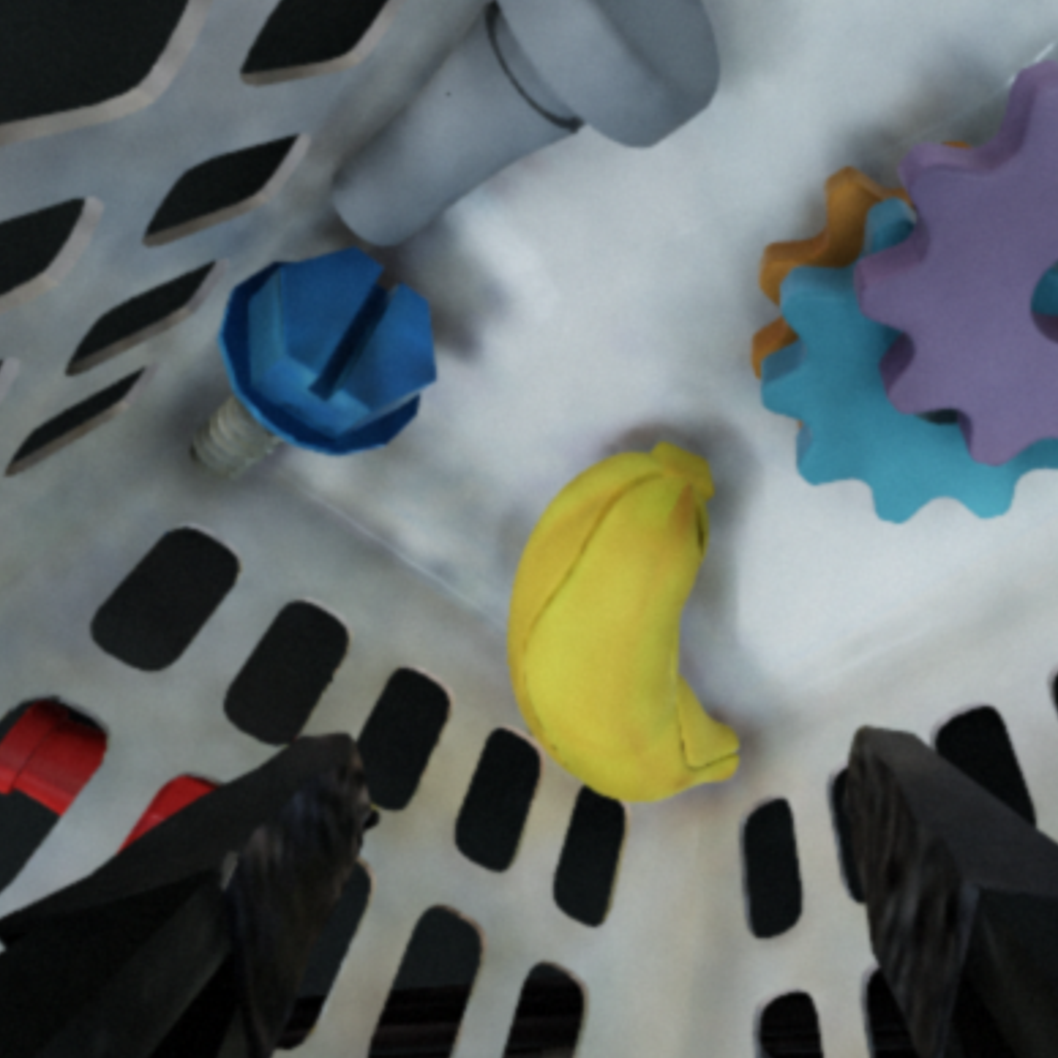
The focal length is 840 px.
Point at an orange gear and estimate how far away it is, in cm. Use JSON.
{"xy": [846, 241], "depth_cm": 12.1}
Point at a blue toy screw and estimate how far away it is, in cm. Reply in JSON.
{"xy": [314, 358], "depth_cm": 11.9}
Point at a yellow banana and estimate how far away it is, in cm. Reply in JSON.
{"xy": [563, 674], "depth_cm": 14.8}
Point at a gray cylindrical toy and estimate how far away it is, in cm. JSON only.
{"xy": [557, 58], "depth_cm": 9.0}
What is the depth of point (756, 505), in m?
0.161
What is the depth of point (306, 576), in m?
0.167
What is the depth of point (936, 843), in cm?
7.7
